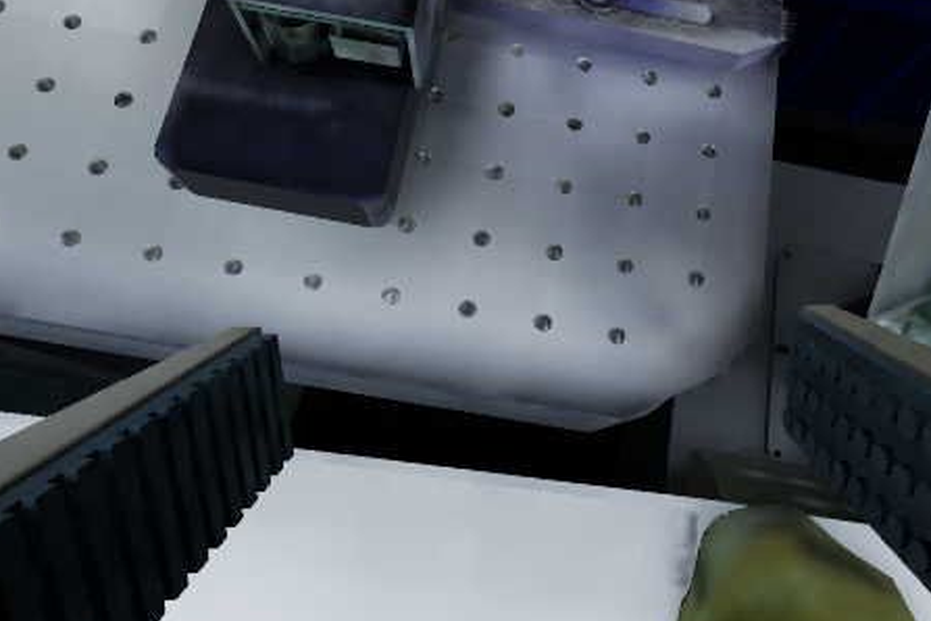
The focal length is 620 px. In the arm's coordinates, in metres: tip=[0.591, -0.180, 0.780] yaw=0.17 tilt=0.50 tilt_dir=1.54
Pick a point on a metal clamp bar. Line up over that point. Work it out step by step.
Metal clamp bar: at (584, 9)
Where the gripper would land: (482, 455)
Error right in the picture ≈ 0.030 m
Error up in the picture ≈ 0.145 m
Picture right, in the arm's axes = (cos(yaw), sin(yaw)) = (cos(0.17), sin(0.17)) = (0.986, 0.169)
Picture up, in the arm's axes = (-sin(yaw), cos(yaw)) = (-0.169, 0.986)
Move = error right * picture right + error up * picture up = 0.030 * (0.986, 0.169) + 0.145 * (-0.169, 0.986) = (0.005, 0.148) m
Target = tip + move = (0.591, -0.180) + (0.005, 0.148) = (0.596, -0.032) m
Distance to move = sqrt(0.005^2 + 0.148^2) = 0.148 m
Lined up before moving (within 0.02 m)? 0.148 >= 0.02, so no
